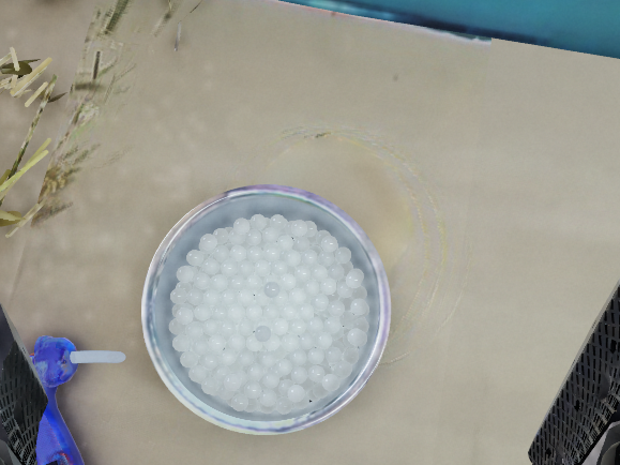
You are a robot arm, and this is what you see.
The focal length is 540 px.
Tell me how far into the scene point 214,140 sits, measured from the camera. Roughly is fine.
0.36 metres

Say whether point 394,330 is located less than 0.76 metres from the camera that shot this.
Yes

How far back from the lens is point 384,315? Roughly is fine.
0.27 metres

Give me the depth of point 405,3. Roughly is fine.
0.39 metres

